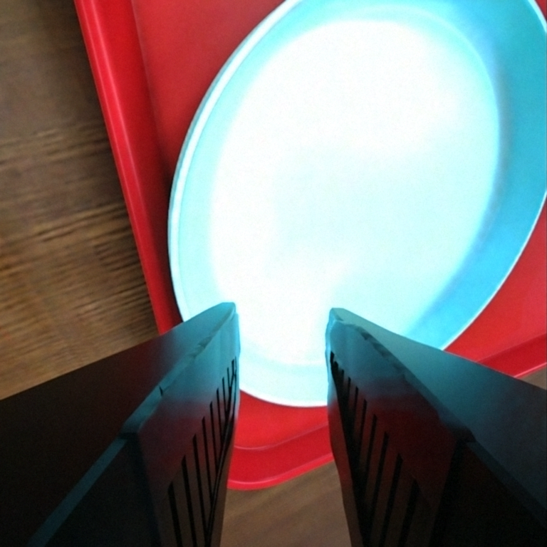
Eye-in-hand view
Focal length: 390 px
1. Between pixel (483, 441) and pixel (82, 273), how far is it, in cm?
15.2 cm
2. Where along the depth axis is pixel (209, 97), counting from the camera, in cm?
10.8 cm
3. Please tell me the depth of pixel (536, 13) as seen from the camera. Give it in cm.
14.1 cm
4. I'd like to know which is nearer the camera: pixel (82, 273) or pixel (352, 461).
pixel (352, 461)
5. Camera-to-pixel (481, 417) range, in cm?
3.5 cm
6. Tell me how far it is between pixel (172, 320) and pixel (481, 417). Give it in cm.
13.3 cm
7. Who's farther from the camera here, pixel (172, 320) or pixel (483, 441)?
pixel (172, 320)
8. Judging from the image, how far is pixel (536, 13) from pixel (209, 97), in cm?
12.6 cm
